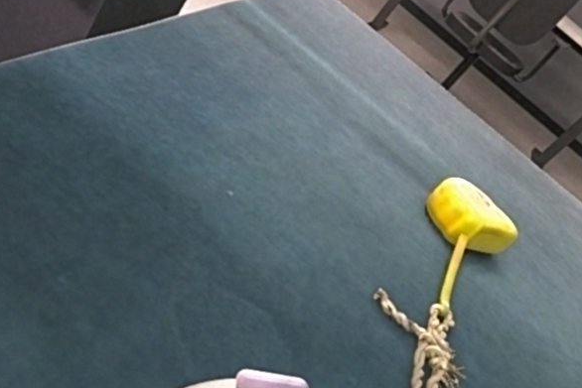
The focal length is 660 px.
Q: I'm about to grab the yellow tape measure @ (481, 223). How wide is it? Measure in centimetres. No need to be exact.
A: About 9 centimetres
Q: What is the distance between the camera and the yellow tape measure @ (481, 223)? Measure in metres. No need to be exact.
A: About 0.55 metres
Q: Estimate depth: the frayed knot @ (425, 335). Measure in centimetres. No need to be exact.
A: About 43 centimetres
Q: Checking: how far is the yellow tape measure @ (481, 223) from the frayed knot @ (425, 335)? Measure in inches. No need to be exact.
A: About 7 inches
